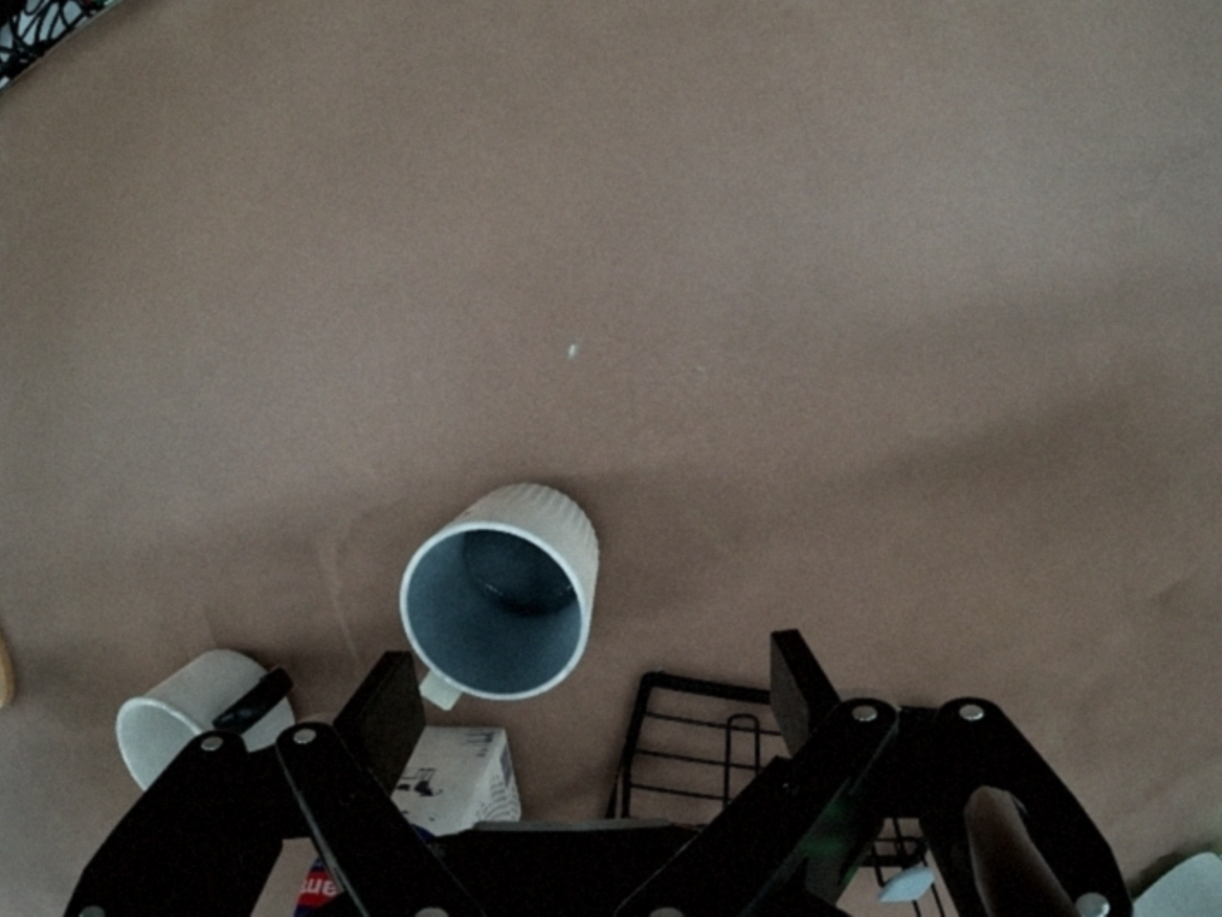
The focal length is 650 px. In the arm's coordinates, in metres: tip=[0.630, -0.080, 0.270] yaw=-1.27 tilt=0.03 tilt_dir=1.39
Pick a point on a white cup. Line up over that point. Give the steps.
White cup: pixel (512, 547)
Going straight down, the gripper lands at: (619, 502)
Error right in the image ≈ -0.058 m
Error up in the image ≈ -0.020 m
Image right, in the arm's axes = (cos(yaw), sin(yaw)) = (cos(-1.27), sin(-1.27)) = (0.296, -0.955)
Image up, in the arm's axes = (-sin(yaw), cos(yaw)) = (0.955, 0.296)
Move = error right × image right + error up × image up = -0.058 × (0.296, -0.955) + (-0.020) × (0.955, 0.296) = (-0.036, 0.049) m
Target = tip + move = (0.630, -0.080) + (-0.036, 0.049) = (0.594, -0.031) m
Length of the move = √((-0.036)² + 0.049²) = 0.061 m
Already lined up (within 0.02 m)? 0.061 ≥ 0.02, so no
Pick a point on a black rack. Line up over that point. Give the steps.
Black rack: pixel (628, 750)
Going straight down, the gripper lands at: (619, 502)
Error right in the image ≈ -0.006 m
Error up in the image ≈ -0.149 m
Image right, in the arm's axes = (cos(yaw), sin(yaw)) = (cos(-1.27), sin(-1.27)) = (0.296, -0.955)
Image up, in the arm's axes = (-sin(yaw), cos(yaw)) = (0.955, 0.296)
Move = error right × image right + error up × image up = -0.006 × (0.296, -0.955) + (-0.149) × (0.955, 0.296) = (-0.144, -0.038) m
Target = tip + move = (0.630, -0.080) + (-0.144, -0.038) = (0.486, -0.118) m
Length of the move = √((-0.144)² + (-0.038)²) = 0.149 m
Already lined up (within 0.02 m)? 0.149 ≥ 0.02, so no
